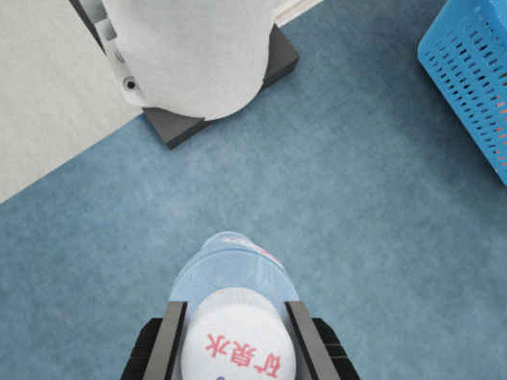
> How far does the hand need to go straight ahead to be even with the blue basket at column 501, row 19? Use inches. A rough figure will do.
5 inches.
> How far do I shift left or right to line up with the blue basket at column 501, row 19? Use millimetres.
201 millimetres right.
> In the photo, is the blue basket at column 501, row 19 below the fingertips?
No.
